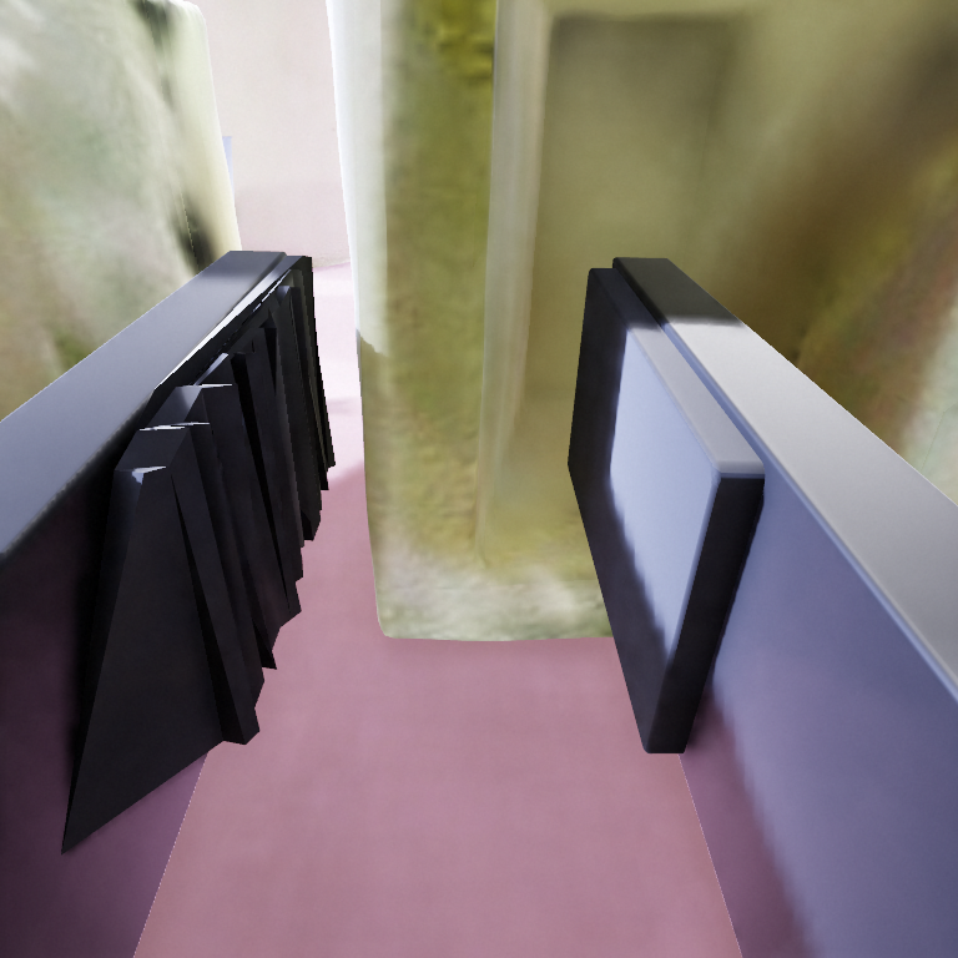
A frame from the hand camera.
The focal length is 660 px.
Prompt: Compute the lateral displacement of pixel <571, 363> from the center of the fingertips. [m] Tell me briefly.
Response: From here, 0.022 m to the right.

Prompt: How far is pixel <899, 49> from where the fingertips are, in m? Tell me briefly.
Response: approx 0.060 m

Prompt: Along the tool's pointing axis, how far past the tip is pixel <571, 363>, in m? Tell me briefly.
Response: About 0.038 m along the axis.

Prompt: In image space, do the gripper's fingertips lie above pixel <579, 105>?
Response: No.

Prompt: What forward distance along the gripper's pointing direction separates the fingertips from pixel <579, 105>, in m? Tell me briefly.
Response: Roughly 0.040 m ahead of the tips.

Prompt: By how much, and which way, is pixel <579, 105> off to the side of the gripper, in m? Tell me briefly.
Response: 0.020 m to the right.

